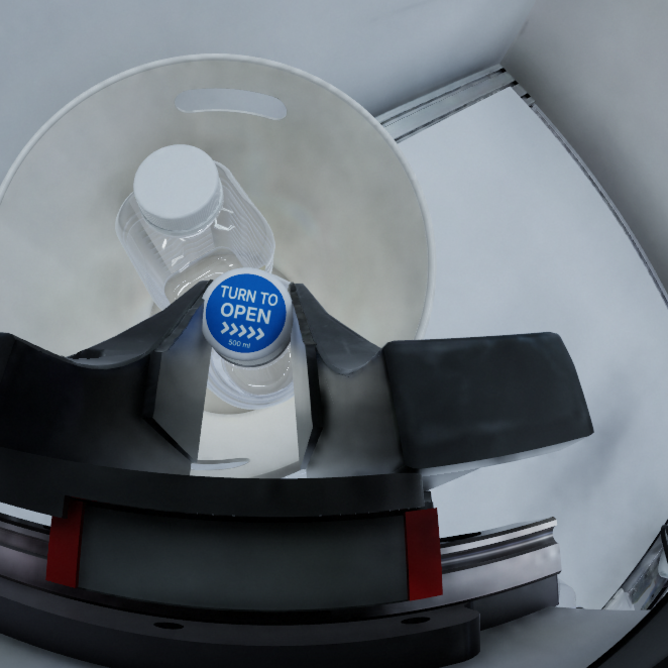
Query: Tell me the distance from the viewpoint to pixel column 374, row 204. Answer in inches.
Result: 7.9 inches
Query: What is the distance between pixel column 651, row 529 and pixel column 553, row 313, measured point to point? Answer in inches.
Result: 15.4 inches
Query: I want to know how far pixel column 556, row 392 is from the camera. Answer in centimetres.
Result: 3.7 centimetres
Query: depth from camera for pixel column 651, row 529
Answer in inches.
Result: 17.7 inches
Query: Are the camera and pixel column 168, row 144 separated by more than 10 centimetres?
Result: Yes
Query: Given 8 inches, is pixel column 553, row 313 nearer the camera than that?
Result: No
